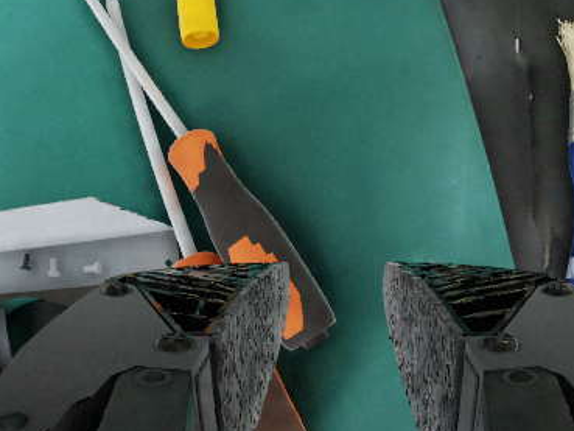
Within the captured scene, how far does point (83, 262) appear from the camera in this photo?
23.3 cm

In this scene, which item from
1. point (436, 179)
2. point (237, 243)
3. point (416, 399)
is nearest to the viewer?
point (416, 399)

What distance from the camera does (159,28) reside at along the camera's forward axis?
0.814ft

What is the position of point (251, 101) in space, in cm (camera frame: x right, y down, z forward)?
(-1.7, -5.3, 23.8)

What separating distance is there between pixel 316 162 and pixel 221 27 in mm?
85

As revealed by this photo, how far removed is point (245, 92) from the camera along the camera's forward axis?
239mm

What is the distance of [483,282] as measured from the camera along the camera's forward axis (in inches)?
3.31

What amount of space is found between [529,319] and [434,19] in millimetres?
208

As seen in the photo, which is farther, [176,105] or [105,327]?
[176,105]

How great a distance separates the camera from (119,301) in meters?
0.08

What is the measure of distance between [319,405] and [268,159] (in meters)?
0.11

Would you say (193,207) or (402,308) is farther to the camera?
(193,207)

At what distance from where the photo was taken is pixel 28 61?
0.833 feet

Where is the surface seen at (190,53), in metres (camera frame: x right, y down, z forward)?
(-0.049, -0.079, 0.244)

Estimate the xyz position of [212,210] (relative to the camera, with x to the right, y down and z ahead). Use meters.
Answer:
(-0.031, -0.002, 0.209)

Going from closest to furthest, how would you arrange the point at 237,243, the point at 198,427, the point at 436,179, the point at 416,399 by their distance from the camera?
1. the point at 198,427
2. the point at 416,399
3. the point at 237,243
4. the point at 436,179

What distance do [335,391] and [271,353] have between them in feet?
0.41

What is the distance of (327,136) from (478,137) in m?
0.07

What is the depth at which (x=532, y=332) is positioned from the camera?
61mm

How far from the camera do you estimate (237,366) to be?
75 millimetres

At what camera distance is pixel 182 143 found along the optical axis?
21.4 cm

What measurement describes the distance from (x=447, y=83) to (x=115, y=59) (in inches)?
6.61
